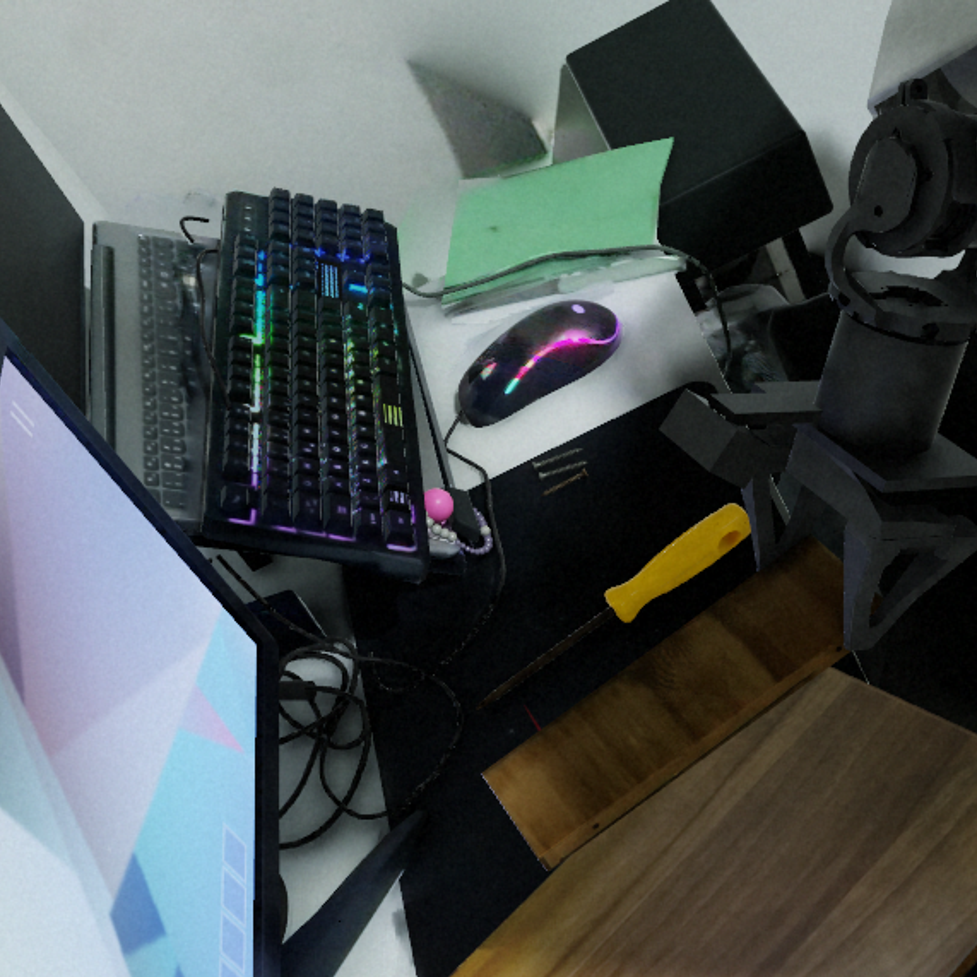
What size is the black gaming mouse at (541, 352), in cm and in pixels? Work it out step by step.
Actual size ≈ 13.8 cm
Edges: (458, 397), (615, 313)
Size in the image = √((615 − 458)² + (397 − 313)²) = 178 px
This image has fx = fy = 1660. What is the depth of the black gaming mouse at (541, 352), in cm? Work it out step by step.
Depth = focal length × actual size / size in the image = 1660 × 13.8 / 178 = 128.7 cm
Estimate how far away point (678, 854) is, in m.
0.887
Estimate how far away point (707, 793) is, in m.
0.912
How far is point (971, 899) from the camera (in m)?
0.804
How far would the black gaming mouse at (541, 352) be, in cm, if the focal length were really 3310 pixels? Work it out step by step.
Depth = focal length × actual size / size in the image = 3310 × 13.8 / 178 = 256.6 cm
